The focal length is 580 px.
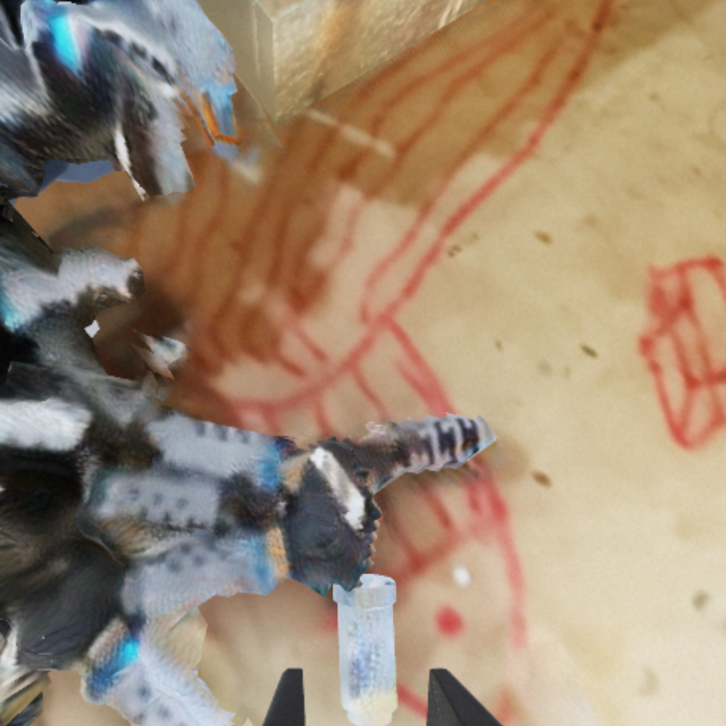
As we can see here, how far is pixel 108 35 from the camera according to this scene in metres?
0.10

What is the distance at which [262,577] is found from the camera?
0.12 meters

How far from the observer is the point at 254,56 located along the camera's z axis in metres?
0.13

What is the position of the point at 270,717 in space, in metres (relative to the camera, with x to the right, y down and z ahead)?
(-0.015, 0.051, 0.091)

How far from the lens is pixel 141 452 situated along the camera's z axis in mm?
127

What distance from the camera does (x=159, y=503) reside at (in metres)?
0.12

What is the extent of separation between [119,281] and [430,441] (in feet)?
0.25

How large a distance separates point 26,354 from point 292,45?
90 mm

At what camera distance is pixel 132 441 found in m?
0.12

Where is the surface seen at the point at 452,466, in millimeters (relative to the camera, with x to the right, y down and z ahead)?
(19, 23, 143)

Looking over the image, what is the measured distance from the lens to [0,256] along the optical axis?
0.10 meters

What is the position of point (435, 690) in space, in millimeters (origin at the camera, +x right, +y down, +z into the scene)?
(11, 54, 108)

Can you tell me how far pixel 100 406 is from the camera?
0.12m

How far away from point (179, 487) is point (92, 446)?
2.1cm

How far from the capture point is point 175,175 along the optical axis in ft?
0.45
